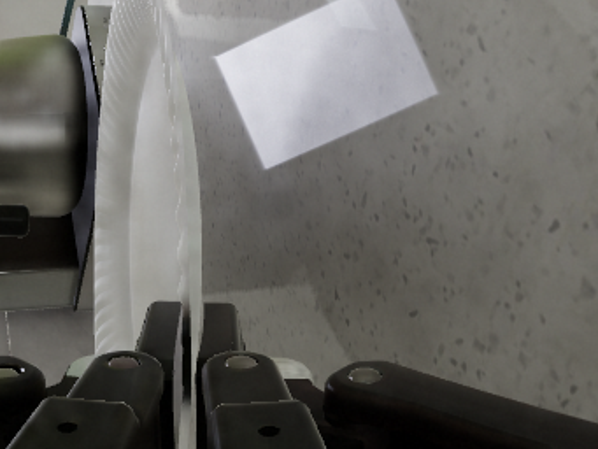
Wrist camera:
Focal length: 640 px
Q1. Give the depth of the white plate at (128, 270) relative to the camera. Measure in m. Format: JSON
A1. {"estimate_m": 0.303}

Q2. Give the depth of the spot at (125, 302) relative to the camera. Measure in m. Format: JSON
A2. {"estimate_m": 0.301}

Q3. Give the depth of the spot at (474, 444) relative to the camera. Measure in m. Format: JSON
A3. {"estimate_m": 0.078}

Q4. Give the depth of the spot at (248, 300) relative to the camera. Measure in m. Format: JSON
A4. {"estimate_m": 0.312}

Q5. Give the depth of the spot at (337, 234) relative to the camera. Measure in m. Format: JSON
A5. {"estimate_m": 0.235}

Q6. Give the depth of the spot at (44, 406) relative to the camera. Measure in m. Format: JSON
A6. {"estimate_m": 0.070}

